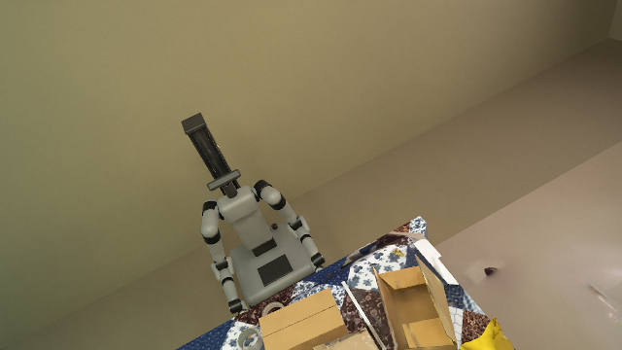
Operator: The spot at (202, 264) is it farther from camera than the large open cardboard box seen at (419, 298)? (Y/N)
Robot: Y.
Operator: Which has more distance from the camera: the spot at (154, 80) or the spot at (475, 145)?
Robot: spot at (475, 145)
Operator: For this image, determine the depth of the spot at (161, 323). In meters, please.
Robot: 2.56
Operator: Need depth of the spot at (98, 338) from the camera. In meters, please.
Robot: 2.61
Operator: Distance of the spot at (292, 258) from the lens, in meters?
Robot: 2.41
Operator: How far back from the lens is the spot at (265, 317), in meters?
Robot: 1.37
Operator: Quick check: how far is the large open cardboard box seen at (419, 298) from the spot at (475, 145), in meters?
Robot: 1.95
